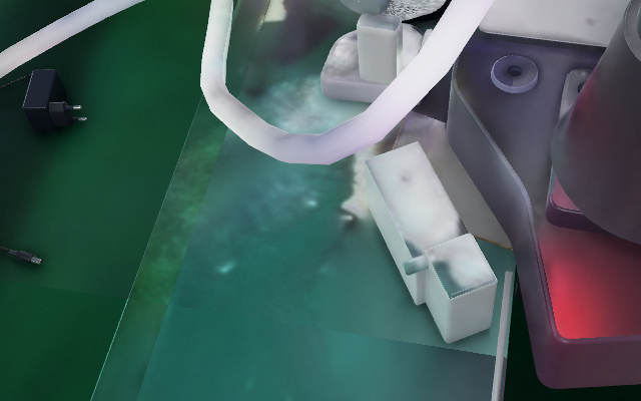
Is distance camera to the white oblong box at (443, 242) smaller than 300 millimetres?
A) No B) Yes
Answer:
A
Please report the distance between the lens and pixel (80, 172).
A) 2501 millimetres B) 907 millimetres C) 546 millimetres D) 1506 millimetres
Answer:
B
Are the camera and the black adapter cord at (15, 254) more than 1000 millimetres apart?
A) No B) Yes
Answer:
A
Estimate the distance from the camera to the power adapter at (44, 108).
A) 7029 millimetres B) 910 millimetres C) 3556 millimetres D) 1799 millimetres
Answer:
B
